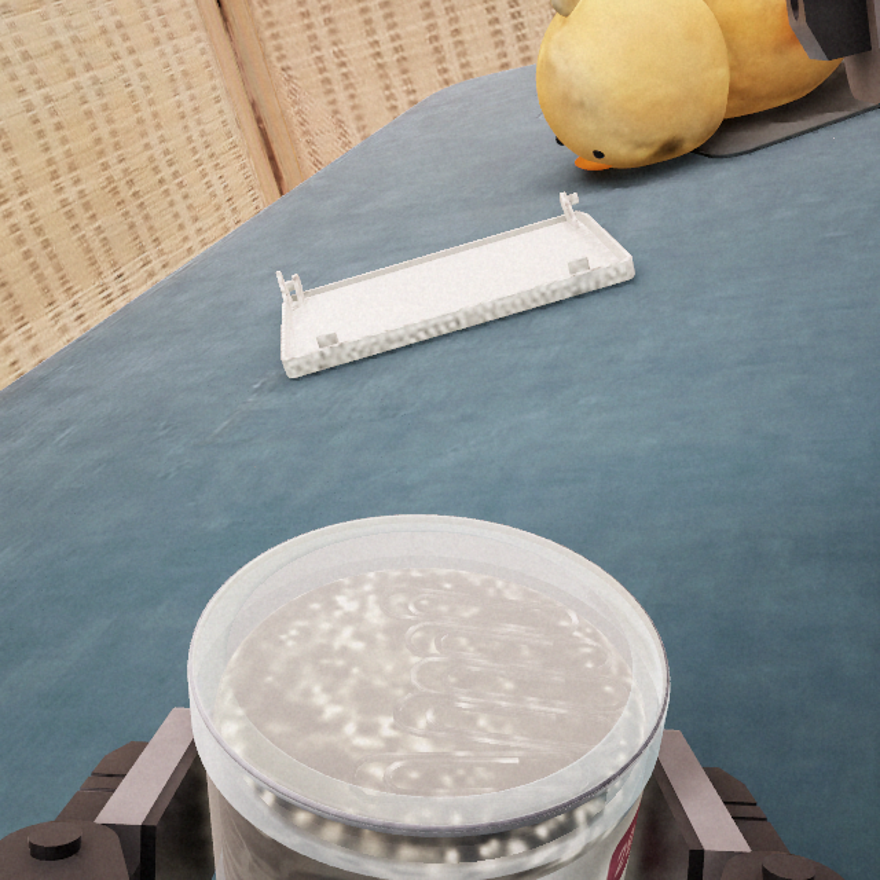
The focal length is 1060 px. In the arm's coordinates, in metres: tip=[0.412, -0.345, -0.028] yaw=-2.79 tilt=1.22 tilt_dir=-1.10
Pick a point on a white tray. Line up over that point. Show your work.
White tray: pixel (316, 318)
Going straight down, the gripper lands at: (444, 850)
Offset right in the picture ≈ -0.071 m
Offset up in the picture ≈ 0.327 m
Picture right, in the arm's axes = (cos(yaw), sin(yaw)) = (cos(-2.79), sin(-2.79)) = (-0.939, -0.344)
Picture up, in the arm's axes = (-sin(yaw), cos(yaw)) = (0.344, -0.939)
Move = offset right × picture right + offset up × picture up = -0.071 × (-0.939, -0.344) + 0.327 × (0.344, -0.939) = (0.179, -0.283) m
Target = tip + move = (0.412, -0.345) + (0.179, -0.283) = (0.591, -0.628) m
Distance to move = √(0.179² + (-0.283)²) = 0.335 m
Lined up to begin with (within 0.02 m)? 0.335 ≥ 0.02, so no
